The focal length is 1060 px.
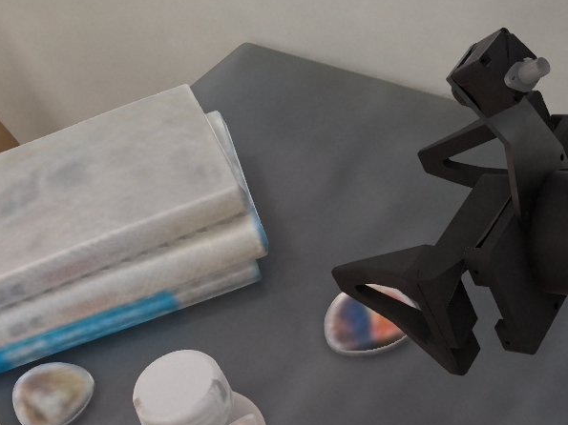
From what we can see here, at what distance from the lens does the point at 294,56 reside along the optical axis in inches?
39.39

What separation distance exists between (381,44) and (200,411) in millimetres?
539

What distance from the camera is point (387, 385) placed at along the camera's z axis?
0.685 meters

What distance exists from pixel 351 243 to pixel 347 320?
0.265 feet

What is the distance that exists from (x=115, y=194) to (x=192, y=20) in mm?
373

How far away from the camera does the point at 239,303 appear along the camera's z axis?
77.4 centimetres

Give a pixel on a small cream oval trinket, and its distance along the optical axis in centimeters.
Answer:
(61, 398), 74.2 centimeters

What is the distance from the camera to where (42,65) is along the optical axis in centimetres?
140.0

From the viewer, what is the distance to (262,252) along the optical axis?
0.763 metres

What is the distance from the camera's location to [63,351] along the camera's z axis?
2.566ft

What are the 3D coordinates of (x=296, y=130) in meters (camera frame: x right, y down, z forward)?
(0.011, -0.071, 0.914)

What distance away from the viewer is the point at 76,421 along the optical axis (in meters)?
0.728

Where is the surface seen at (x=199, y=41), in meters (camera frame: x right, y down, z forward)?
(-0.089, -0.180, 1.115)

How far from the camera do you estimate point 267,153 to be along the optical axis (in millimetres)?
899
